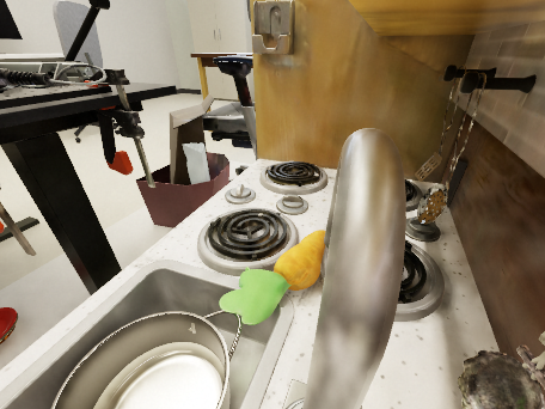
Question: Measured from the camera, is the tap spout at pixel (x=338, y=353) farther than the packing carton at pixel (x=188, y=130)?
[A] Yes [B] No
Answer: B

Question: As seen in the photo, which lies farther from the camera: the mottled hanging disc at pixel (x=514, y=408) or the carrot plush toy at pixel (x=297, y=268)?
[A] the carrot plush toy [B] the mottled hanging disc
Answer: A

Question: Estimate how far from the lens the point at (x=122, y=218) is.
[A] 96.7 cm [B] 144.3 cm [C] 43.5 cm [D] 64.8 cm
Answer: B

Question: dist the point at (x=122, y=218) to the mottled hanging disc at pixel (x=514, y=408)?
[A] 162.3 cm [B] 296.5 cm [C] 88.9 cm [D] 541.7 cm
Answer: A

